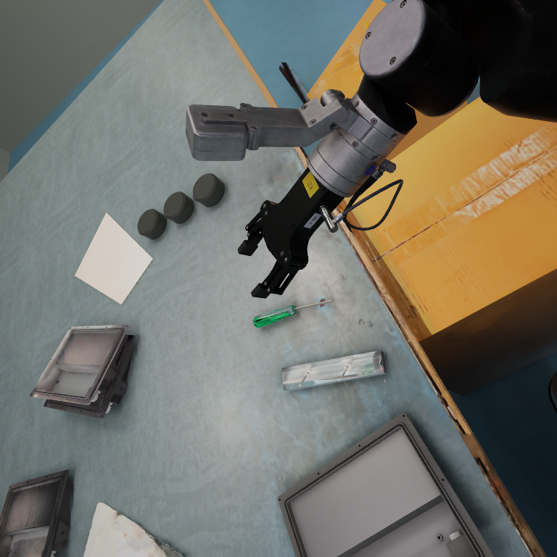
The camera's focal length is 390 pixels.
**Which one is less deep in the scene, the flat silvery bar located at <348, 363> or the dark grey end cap located at <179, 212>?**
The flat silvery bar.

**Which object, the table located at <529, 534> or the point at <545, 284>, has more distance to the camera?**
The point at <545, 284>.

**Please report the distance between the lens and the white paper located at <108, 258>.**
Around 100.8 centimetres.

**Checking: how far is the point at <478, 197> from the white paper located at <108, 258>?**
Around 84.7 centimetres.

**depth from camera for the point at <387, 254>**
Around 67.2 centimetres.

**Which is farther away in this picture, the point at <487, 25> or the point at <478, 197>?**
The point at <478, 197>.

